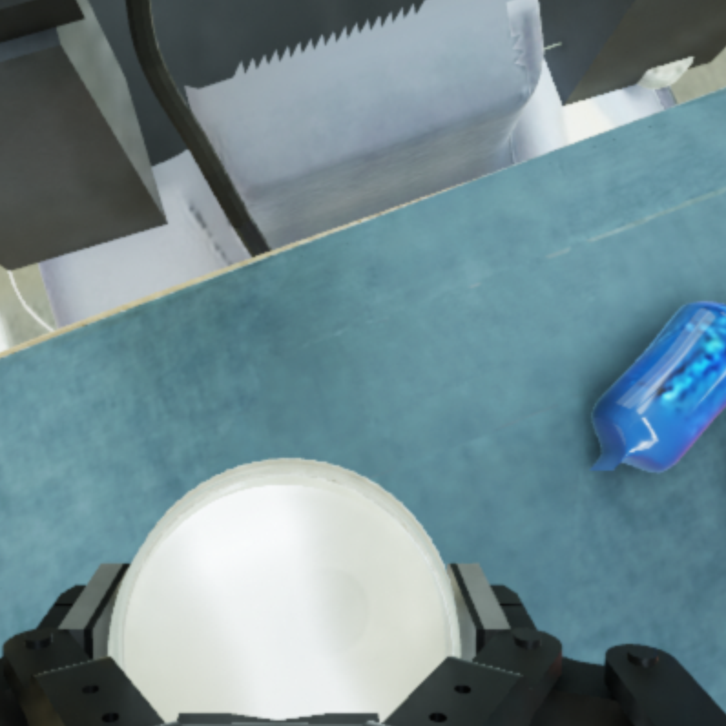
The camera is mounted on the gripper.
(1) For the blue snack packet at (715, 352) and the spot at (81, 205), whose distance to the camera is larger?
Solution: spot at (81, 205)
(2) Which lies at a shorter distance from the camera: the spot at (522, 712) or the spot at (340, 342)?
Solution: spot at (522, 712)
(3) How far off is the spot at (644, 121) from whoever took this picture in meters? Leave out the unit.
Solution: 0.431
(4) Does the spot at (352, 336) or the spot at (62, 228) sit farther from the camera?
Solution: spot at (62, 228)
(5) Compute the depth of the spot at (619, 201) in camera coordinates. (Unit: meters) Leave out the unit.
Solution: 0.426
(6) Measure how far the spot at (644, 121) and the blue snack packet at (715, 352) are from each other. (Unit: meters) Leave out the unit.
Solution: 0.127
